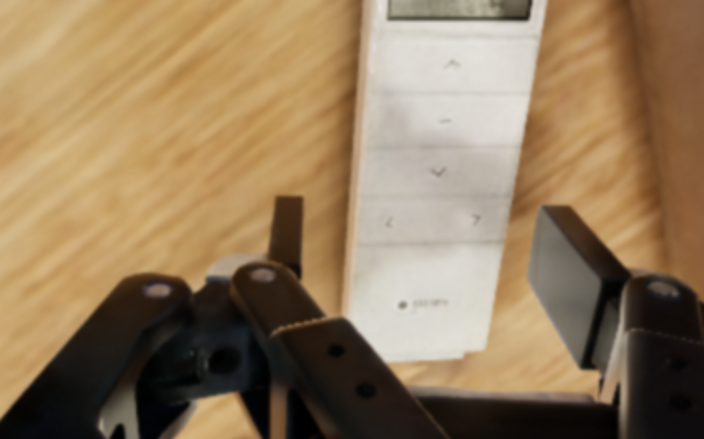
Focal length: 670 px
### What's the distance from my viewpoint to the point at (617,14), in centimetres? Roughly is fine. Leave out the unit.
19

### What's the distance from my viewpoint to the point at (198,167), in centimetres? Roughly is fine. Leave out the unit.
18

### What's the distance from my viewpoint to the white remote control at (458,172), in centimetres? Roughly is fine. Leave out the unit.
18

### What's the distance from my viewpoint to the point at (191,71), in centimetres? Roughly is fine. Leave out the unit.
17

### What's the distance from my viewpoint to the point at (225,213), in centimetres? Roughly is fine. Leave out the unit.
19

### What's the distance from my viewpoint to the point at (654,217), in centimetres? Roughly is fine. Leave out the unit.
22

